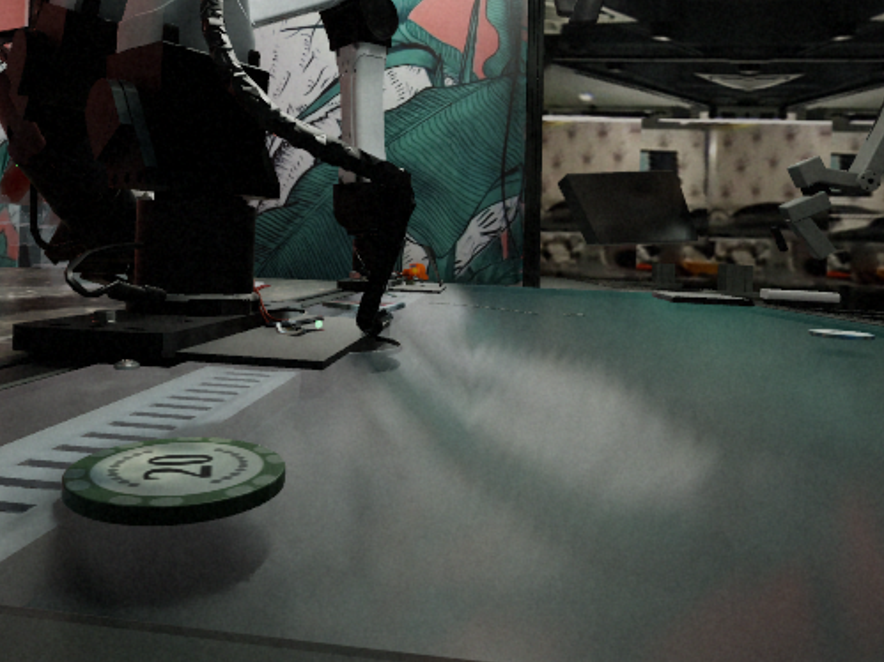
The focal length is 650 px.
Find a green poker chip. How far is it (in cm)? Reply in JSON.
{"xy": [185, 492], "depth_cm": 10.9}
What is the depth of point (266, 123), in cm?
26.6
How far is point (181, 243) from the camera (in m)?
0.325
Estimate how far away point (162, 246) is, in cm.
32.6
